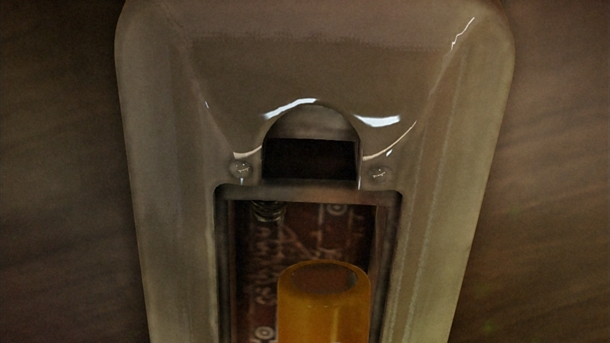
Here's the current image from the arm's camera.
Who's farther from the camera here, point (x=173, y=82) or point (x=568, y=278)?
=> Point (x=568, y=278) is farther.
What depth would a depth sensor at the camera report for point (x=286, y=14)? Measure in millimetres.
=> Approximately 81 mm.
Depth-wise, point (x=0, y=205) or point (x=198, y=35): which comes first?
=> Point (x=198, y=35) is closest.
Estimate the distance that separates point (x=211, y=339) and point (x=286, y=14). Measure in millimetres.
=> 51 mm
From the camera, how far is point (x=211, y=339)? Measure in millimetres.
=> I'd say 106 mm.
